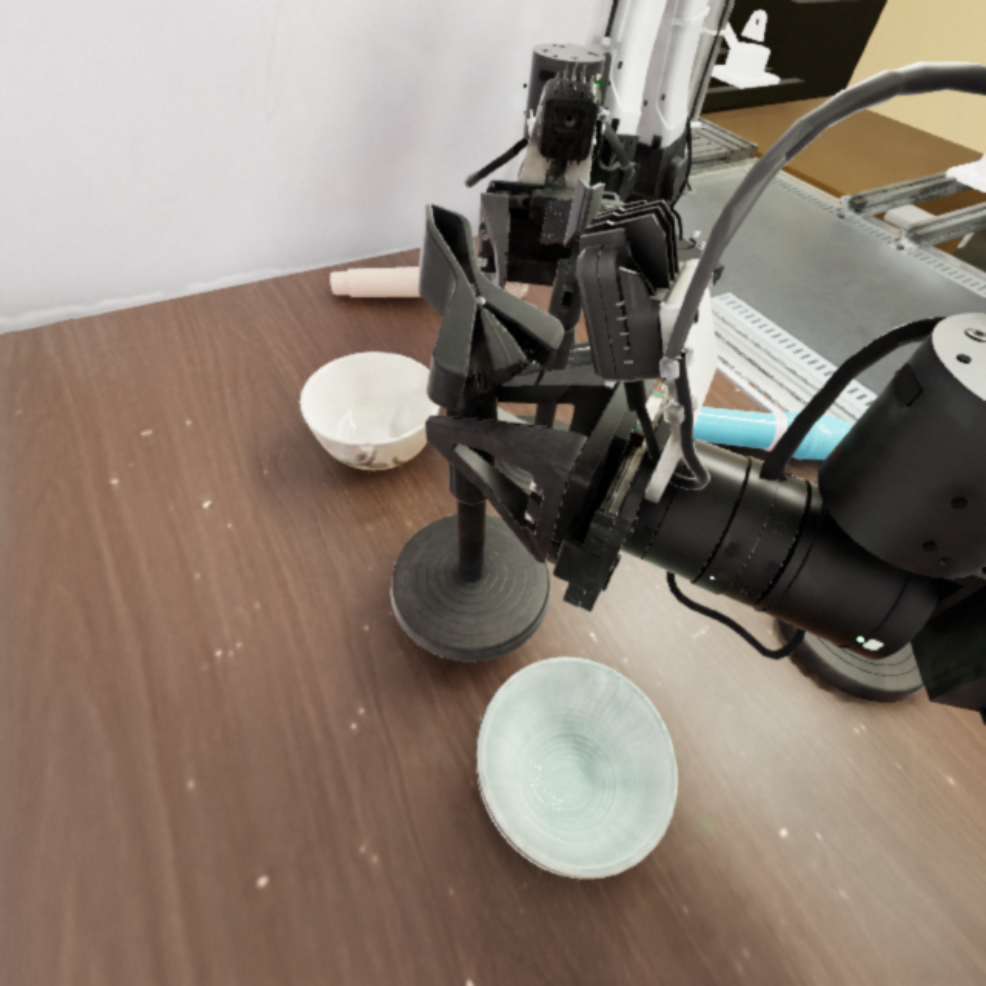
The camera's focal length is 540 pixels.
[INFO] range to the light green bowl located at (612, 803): 315 millimeters
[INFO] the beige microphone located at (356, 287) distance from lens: 639 millimeters
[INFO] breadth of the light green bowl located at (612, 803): 109 millimeters
